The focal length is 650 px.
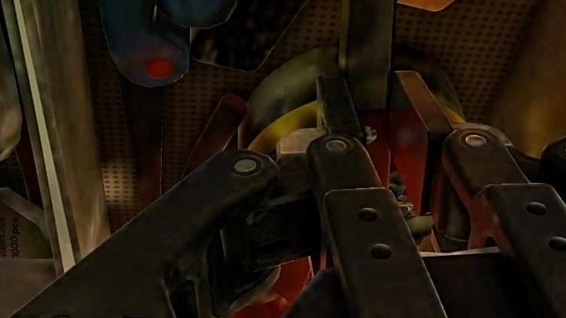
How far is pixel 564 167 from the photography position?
12.1 cm

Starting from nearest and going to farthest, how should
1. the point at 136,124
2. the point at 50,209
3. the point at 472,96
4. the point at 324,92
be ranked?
the point at 324,92 < the point at 50,209 < the point at 136,124 < the point at 472,96

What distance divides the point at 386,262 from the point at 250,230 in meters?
0.037

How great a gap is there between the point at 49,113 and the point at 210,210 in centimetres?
7.4

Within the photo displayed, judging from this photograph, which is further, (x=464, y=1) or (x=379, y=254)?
(x=464, y=1)

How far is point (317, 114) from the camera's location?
0.168m

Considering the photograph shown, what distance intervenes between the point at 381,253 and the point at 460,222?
0.048 meters

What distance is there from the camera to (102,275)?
0.309 ft

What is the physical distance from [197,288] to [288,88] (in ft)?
0.363

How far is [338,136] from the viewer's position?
12.9 centimetres

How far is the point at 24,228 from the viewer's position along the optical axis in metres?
0.226

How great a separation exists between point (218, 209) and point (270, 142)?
90 mm

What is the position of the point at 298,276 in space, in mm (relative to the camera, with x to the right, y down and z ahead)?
(5, 37, 205)

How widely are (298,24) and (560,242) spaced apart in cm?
13.2

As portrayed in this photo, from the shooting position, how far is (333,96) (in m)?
0.152

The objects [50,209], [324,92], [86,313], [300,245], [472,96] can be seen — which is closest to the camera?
[86,313]

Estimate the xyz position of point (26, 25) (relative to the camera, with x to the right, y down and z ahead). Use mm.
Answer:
(-56, -29, 144)

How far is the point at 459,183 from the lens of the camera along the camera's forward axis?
4.68 inches

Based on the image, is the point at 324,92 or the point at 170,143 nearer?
the point at 324,92

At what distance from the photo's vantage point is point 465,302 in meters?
0.092

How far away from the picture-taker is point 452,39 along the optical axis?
0.216 meters

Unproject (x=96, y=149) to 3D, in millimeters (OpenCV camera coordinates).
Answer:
(-67, -3, 235)

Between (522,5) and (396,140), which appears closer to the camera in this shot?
(396,140)
